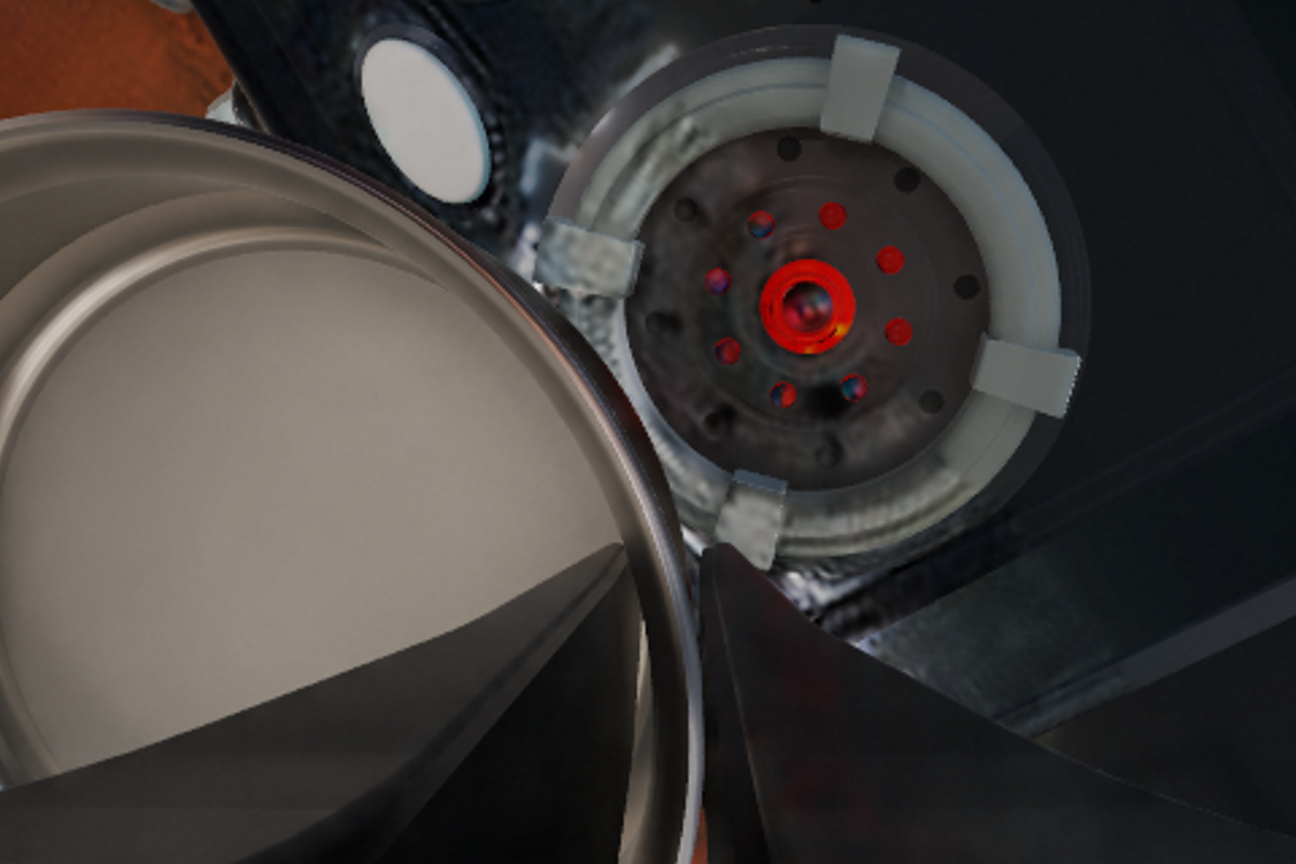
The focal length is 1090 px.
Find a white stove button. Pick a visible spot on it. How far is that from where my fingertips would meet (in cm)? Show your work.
Where the fingertips would meet: pixel (666, 580), depth ≈ 10.3 cm
White stove button: pixel (444, 139), depth ≈ 18.2 cm
Ahead = object depth − fingertip depth = 18.2 − 10.3 = 7.9 cm
Right of the fingertips ≈ -4.1 cm
Down from the fingertips ≈ -5.6 cm
Distance = √(ahead² + right² + down²) = √(7.9² + (-4.1)² + (-5.6)²) = 10.5 cm
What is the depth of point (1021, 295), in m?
0.168
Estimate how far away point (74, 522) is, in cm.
12.2
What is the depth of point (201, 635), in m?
0.121
